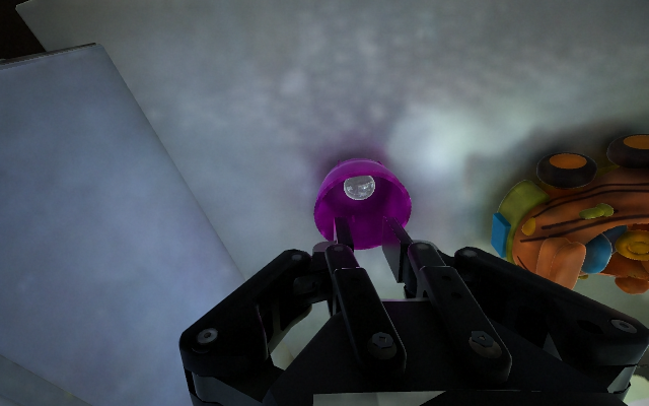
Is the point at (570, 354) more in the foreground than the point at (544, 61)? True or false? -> true
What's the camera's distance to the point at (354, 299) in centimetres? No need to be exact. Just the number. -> 9
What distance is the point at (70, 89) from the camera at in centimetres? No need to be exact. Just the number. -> 13
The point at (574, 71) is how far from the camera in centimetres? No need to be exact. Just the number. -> 17
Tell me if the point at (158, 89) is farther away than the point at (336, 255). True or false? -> true
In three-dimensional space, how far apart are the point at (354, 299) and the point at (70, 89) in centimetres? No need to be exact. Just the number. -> 15
